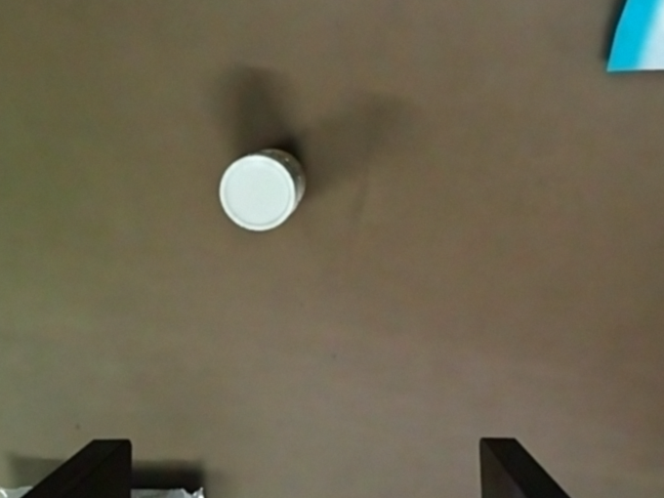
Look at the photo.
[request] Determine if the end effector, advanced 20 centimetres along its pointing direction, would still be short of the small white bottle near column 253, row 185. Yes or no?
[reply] No
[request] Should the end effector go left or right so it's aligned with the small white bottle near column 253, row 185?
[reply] Left
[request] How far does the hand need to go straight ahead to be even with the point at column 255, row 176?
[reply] 9.5 centimetres
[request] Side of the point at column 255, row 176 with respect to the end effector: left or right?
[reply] Left
